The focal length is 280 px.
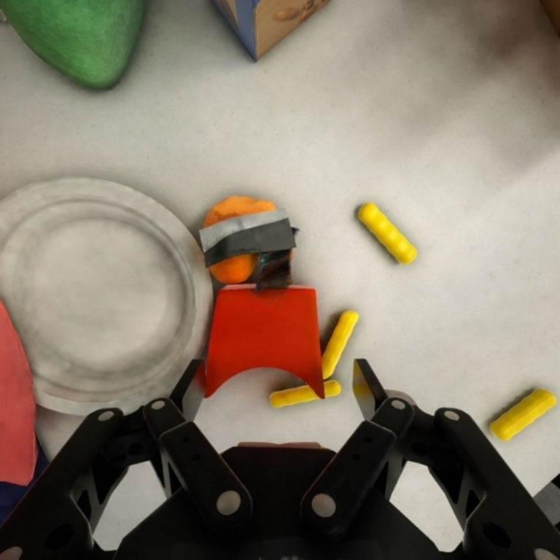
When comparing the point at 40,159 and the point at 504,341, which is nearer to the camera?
the point at 40,159

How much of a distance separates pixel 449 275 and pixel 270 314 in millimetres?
136

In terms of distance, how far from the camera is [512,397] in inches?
8.44

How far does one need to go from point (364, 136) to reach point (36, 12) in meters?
0.184

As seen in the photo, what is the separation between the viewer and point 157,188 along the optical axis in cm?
18.8

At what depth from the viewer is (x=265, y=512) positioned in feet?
0.251

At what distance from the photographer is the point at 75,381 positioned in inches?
7.43

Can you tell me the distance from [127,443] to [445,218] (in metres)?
0.227

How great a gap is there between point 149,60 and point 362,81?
14.1cm

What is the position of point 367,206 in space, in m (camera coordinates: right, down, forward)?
(0.059, -0.049, 0.185)

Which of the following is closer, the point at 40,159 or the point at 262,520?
the point at 262,520

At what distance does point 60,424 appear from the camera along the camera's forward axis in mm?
203

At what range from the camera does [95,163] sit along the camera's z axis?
0.608 ft

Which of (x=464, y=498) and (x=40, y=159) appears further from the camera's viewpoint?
(x=40, y=159)

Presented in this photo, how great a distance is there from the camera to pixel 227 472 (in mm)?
81

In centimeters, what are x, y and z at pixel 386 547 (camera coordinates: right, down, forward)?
(2.6, 6.6, 6.8)

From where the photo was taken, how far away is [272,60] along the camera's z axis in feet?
0.600

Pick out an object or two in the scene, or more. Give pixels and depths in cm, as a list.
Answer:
- orange toy fruit (245, 236): 14.2 cm
- yellow toy fry (352, 317): 19.0 cm
